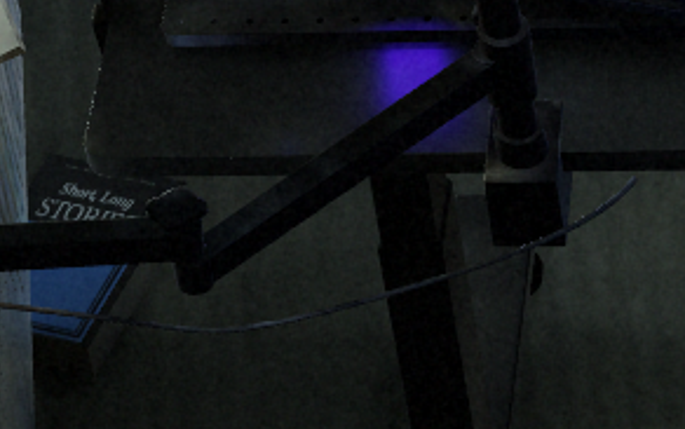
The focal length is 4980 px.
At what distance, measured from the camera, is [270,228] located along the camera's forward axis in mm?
3148

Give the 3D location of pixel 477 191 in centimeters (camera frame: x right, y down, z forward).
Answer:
(11.8, -2.0, 435.0)

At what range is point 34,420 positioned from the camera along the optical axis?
4054 millimetres

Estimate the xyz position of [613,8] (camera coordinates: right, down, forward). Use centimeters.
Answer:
(18.3, -13.9, 337.2)

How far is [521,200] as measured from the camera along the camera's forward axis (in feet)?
10.779

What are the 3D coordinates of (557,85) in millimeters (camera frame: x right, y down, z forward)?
(144, -86, 3341)

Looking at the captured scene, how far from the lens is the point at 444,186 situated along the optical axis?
3790mm

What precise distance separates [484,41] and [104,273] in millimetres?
1133

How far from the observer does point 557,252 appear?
428.5 cm

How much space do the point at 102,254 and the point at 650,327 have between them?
1166 millimetres

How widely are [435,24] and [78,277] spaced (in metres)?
0.964

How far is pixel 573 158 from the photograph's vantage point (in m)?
3.298

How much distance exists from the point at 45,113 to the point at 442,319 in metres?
0.786

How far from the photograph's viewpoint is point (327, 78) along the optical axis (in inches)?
132.89

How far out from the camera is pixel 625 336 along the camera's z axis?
13.792 ft

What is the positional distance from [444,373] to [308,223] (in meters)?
0.523

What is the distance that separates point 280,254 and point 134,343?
0.155m

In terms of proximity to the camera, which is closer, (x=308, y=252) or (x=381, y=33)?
(x=381, y=33)

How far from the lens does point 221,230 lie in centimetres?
313.7
